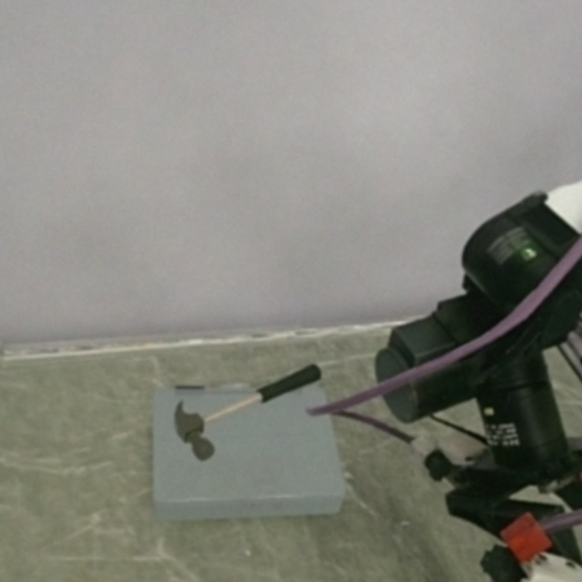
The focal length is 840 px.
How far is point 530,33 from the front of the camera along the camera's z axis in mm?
884

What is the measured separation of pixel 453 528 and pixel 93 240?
47.0cm

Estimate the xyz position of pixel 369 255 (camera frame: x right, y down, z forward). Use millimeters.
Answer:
(96, -43, 1021)

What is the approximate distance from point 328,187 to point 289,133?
88mm

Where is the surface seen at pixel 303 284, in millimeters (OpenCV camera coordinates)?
(15, -8, 1022)

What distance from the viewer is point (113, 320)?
97.5 cm

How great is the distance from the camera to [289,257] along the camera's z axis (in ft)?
3.240

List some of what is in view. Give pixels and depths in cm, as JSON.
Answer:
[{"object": "hammer", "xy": [190, 433], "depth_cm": 79.1}]

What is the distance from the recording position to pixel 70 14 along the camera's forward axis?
2.435ft

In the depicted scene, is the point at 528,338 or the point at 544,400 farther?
the point at 544,400

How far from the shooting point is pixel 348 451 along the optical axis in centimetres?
85.9

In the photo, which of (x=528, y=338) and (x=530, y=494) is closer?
(x=528, y=338)

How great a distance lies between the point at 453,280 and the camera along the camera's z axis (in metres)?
1.089

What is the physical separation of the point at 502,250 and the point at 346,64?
14.30 inches

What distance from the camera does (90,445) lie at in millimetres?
830

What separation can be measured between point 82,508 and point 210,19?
46.4 centimetres

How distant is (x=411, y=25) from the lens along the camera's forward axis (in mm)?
840

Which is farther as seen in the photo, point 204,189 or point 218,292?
point 218,292
